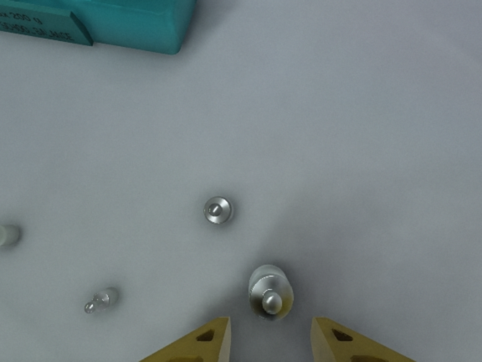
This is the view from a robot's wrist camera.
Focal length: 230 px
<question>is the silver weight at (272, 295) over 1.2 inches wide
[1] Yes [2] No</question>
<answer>[2]</answer>
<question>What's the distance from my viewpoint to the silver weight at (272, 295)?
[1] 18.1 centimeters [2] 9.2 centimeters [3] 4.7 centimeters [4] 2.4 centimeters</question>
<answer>[2]</answer>
